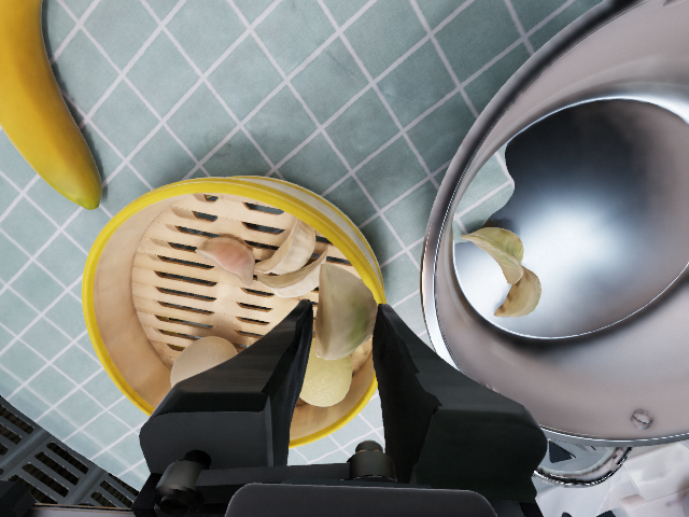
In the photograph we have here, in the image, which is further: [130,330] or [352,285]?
[130,330]

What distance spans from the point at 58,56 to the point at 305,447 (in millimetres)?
420

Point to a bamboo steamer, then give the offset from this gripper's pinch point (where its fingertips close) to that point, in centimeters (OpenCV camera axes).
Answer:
(143, 229), offset (-15.4, -4.8, 8.0)

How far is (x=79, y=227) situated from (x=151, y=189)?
82 millimetres

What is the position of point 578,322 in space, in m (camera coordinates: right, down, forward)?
(0.212, 0.058, 0.239)

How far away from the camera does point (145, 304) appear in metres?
0.23

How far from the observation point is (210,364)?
0.20 m

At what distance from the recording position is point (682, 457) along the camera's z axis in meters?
0.36

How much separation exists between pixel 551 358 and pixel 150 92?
0.40 meters

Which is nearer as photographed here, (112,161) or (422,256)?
(422,256)

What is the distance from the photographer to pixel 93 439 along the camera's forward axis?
1.038ft

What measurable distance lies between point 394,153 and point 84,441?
1.563 ft

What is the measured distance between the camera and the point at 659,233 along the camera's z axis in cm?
21.0

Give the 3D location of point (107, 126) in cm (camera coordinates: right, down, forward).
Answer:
(-18.6, -10.4, 20.7)

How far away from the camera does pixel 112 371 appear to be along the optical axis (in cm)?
20.1

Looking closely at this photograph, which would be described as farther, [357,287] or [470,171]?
[470,171]

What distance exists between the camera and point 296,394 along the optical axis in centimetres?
9.5

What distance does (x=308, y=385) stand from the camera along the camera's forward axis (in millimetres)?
195

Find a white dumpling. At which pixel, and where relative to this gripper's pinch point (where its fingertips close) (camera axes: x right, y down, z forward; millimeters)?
[300,277], offset (-32, -13, 67)
